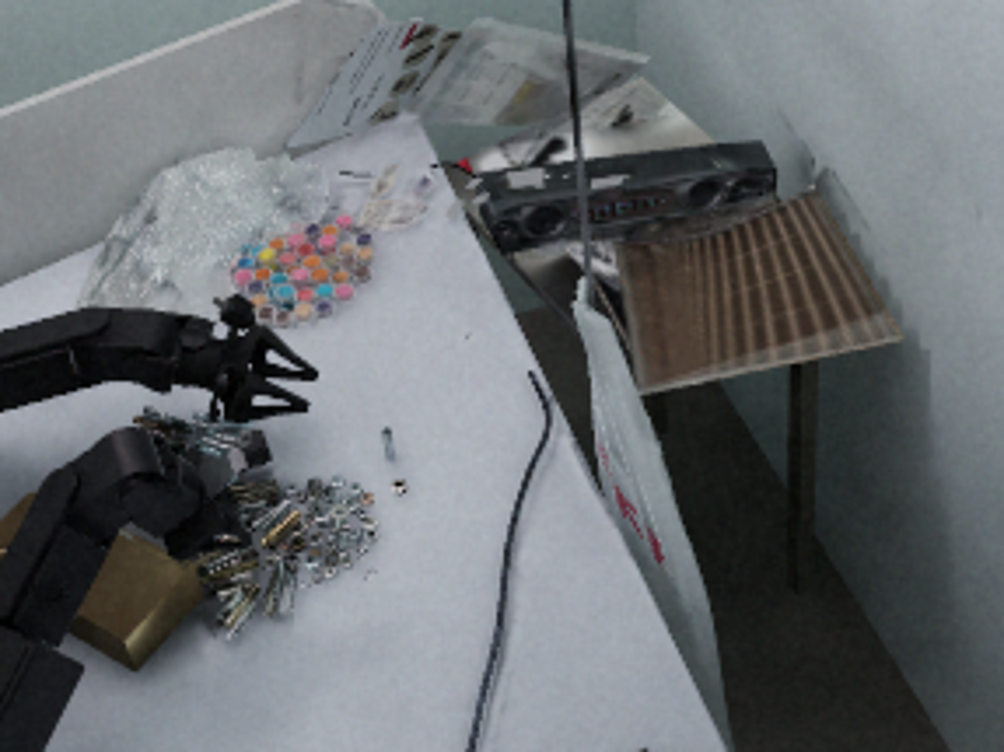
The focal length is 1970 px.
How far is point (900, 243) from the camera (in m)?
2.341
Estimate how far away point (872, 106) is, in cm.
230.1
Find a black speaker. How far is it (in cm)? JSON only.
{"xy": [687, 183], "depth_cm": 245.2}
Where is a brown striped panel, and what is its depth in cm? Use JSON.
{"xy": [757, 313], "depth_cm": 236.8}
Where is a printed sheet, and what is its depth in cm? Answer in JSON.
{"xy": [397, 61], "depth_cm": 255.8}
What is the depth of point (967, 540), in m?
2.416
